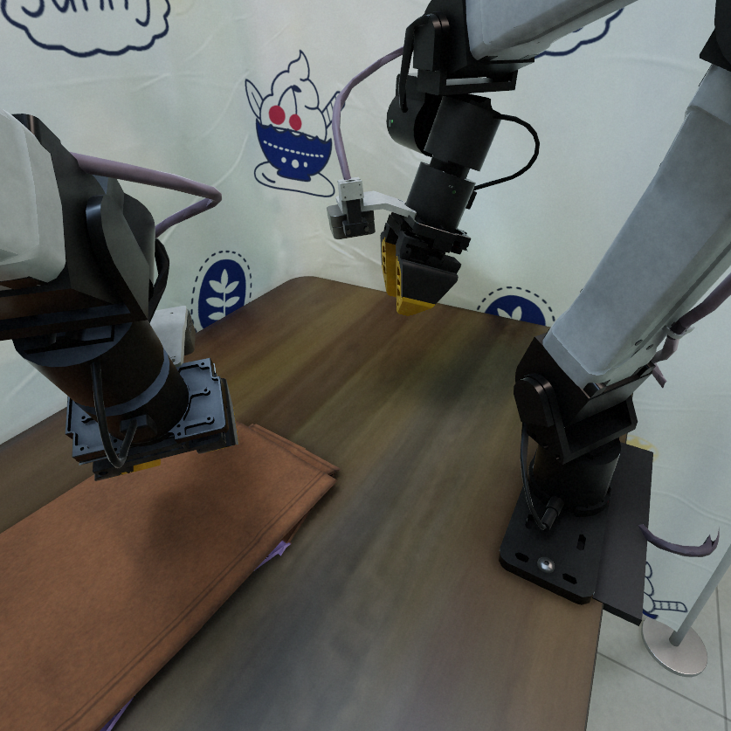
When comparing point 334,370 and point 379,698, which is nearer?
point 379,698

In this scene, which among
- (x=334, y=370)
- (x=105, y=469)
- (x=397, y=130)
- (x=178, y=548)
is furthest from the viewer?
(x=334, y=370)

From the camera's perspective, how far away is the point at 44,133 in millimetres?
150

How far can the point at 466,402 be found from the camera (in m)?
0.520

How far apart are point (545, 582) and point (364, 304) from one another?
505 mm

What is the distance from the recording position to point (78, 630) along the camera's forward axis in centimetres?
33.0

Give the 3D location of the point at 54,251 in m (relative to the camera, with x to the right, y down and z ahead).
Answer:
(-0.103, -0.039, 0.146)

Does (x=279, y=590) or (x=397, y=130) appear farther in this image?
(x=397, y=130)

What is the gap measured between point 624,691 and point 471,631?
871 millimetres

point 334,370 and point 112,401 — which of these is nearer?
point 112,401

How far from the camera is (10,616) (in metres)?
0.341

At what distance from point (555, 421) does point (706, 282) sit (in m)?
0.138

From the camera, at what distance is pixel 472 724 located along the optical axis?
279 mm

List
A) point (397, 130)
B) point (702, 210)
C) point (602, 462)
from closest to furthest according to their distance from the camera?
point (702, 210)
point (602, 462)
point (397, 130)

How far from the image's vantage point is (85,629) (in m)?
0.330

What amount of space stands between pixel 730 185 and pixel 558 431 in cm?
19.5

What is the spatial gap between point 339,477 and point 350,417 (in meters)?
0.087

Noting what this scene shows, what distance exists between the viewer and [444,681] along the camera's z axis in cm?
29.8

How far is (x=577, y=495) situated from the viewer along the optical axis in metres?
0.366

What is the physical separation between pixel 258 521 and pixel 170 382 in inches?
6.49

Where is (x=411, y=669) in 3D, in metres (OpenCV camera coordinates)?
(0.032, 0.199, 0.305)

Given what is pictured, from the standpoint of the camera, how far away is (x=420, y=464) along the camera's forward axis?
44.7 centimetres

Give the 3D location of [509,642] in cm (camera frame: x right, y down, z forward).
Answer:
(10.0, 18.9, 31.3)
